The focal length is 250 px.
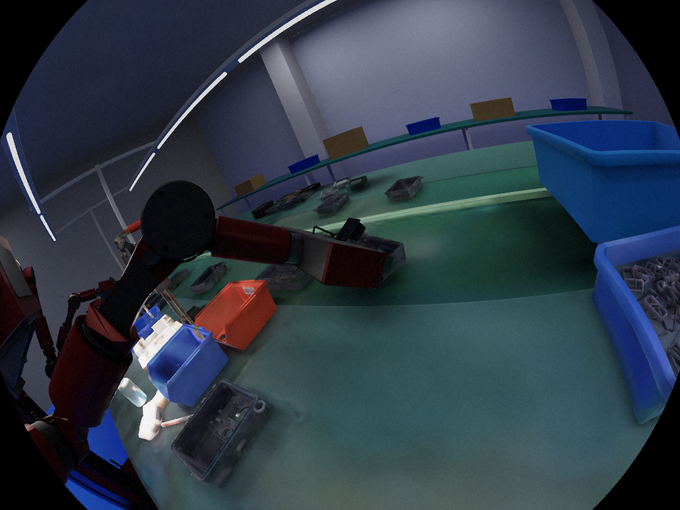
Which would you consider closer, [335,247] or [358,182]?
[335,247]

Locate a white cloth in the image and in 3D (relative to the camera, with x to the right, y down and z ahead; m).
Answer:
(154, 424), at (-0.311, 0.283, 0.262)

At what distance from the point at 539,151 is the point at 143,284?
63.3 centimetres

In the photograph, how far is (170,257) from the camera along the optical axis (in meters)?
0.149

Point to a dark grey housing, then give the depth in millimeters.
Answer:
(208, 464), 201 millimeters

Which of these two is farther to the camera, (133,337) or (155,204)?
(133,337)

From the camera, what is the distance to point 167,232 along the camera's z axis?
5.78 inches

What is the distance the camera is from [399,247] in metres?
0.402

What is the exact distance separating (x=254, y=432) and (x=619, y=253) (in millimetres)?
492

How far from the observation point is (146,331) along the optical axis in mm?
489

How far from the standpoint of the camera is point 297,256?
0.948ft

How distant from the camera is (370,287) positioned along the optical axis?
0.903ft

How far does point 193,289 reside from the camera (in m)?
0.718

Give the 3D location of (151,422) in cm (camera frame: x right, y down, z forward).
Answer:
(-32.1, 28.4, 26.3)

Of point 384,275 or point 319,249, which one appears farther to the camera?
point 384,275

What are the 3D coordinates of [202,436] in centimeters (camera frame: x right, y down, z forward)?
(-19.3, 25.5, 24.3)

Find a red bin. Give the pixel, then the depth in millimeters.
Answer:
[241, 313], 398 millimeters

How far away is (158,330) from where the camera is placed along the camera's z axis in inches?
19.54

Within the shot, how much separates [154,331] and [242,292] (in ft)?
0.966

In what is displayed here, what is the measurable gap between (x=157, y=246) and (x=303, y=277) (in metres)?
0.378
